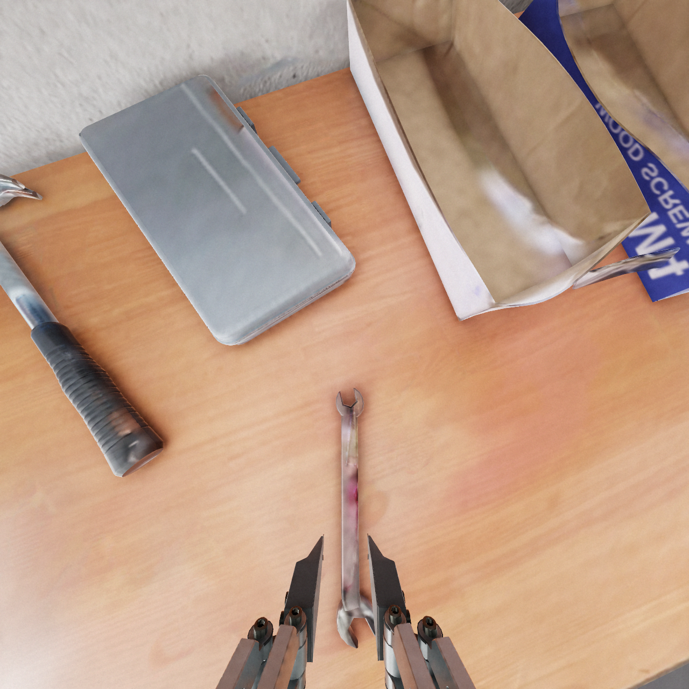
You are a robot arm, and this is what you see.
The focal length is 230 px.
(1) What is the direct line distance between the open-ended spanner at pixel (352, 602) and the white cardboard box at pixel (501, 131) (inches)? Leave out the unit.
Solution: 17.4
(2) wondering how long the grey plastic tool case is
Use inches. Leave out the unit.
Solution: 9.1
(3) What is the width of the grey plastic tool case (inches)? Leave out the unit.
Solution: 5.3
